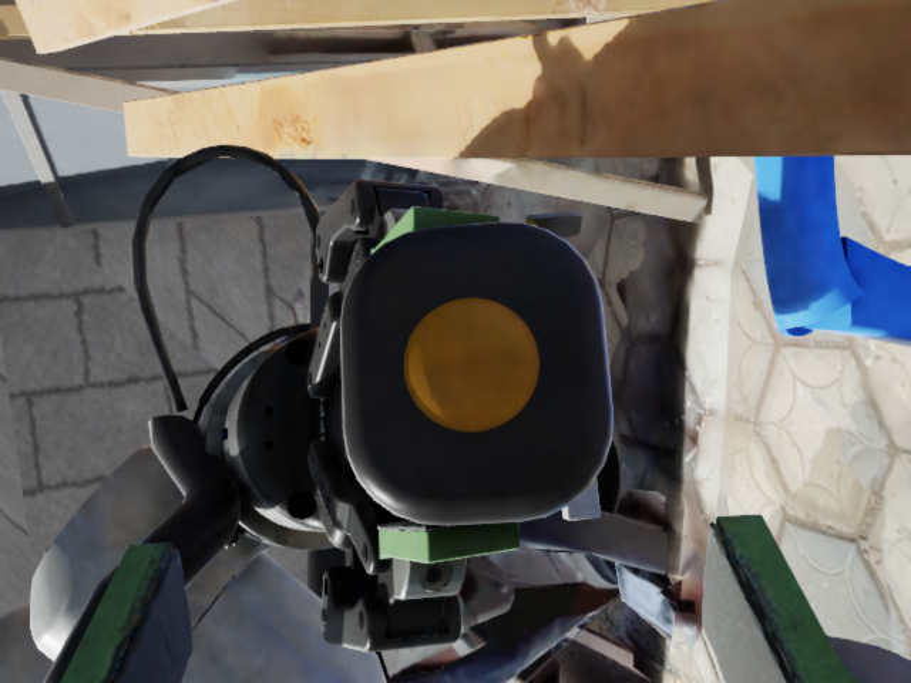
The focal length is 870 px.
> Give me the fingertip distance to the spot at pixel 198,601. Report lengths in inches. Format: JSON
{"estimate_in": 10.4}
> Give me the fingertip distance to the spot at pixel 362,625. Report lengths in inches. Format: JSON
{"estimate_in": 3.4}
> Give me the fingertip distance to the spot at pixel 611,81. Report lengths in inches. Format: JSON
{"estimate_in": 9.0}
